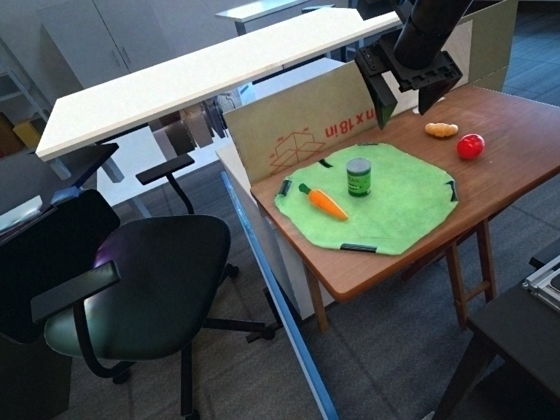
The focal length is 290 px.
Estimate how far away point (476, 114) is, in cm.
68.5
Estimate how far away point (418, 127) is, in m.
0.697
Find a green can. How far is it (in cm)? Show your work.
Pixel: (359, 173)
Edges: (358, 158), (358, 198)
Size in pixels = 198 − 158 = 40 px
True size ≈ 7.3 cm
Distance from the camera = focal length × true size ÷ size in pixels = 290 × 7.3 ÷ 40 = 52.9 cm
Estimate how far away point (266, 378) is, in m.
1.018
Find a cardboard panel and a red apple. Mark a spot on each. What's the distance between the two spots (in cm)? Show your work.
Cardboard panel: at (288, 123), depth ≈ 63.8 cm
Red apple: at (472, 144), depth ≈ 54.6 cm
Difference across the image ≈ 34.6 cm
Depth difference = 63.8 − 54.6 = 9.2 cm
Total distance = √(difference across the image² + depth difference²) = √(34.6² + 9.2²) = 35.8 cm
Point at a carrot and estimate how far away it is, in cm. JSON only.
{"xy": [321, 199], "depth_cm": 53.7}
